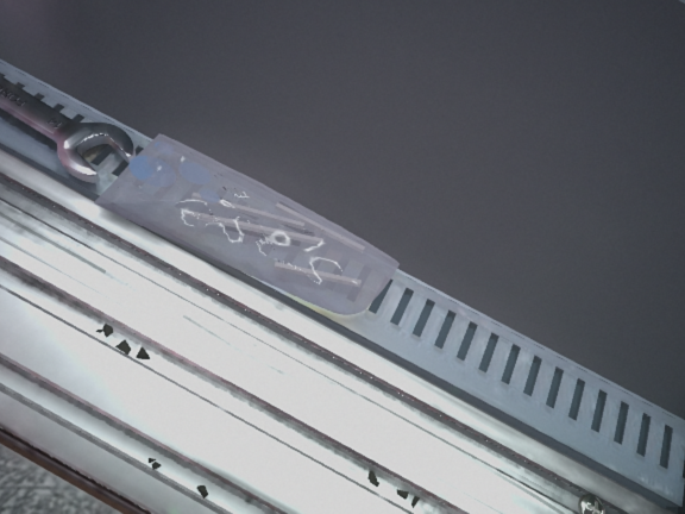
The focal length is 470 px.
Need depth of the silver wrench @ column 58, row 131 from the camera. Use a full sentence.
The z-distance from the camera to the silver wrench @ column 58, row 131 is 21.5 cm.
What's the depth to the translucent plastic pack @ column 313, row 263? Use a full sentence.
From the look of it, the translucent plastic pack @ column 313, row 263 is 20.2 cm from the camera.
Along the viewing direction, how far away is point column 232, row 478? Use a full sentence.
Point column 232, row 478 is at a depth of 17.5 cm.
